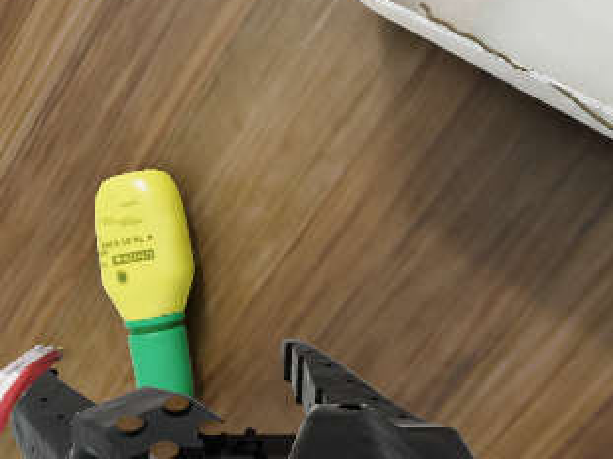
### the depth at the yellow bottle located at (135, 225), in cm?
It's 24.7 cm away.

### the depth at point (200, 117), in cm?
It's 26.6 cm away.

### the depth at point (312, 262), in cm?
It's 25.4 cm away.

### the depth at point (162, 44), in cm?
It's 27.0 cm away.

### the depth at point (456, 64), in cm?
It's 23.6 cm away.

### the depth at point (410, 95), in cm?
It's 24.1 cm away.

